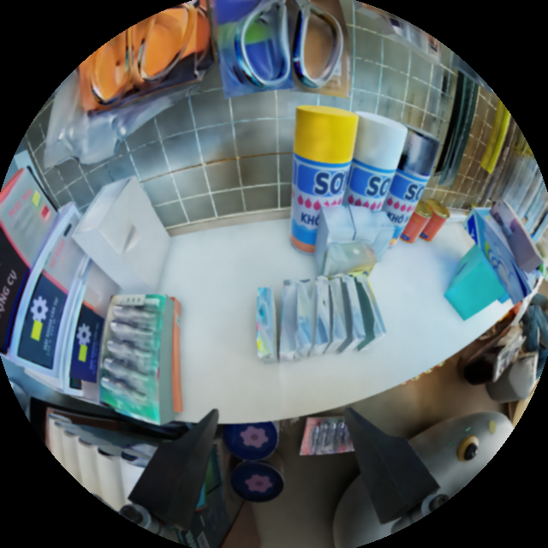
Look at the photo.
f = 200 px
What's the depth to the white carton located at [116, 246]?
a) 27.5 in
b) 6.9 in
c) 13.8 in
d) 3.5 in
b

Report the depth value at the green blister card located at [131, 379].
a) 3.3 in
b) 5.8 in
b

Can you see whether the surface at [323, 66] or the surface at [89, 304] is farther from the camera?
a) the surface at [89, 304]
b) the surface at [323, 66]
a

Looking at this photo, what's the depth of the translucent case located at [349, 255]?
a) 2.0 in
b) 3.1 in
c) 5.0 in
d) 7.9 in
d

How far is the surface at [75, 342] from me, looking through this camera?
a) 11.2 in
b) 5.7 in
b

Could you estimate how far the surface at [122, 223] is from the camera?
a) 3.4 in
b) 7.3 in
b

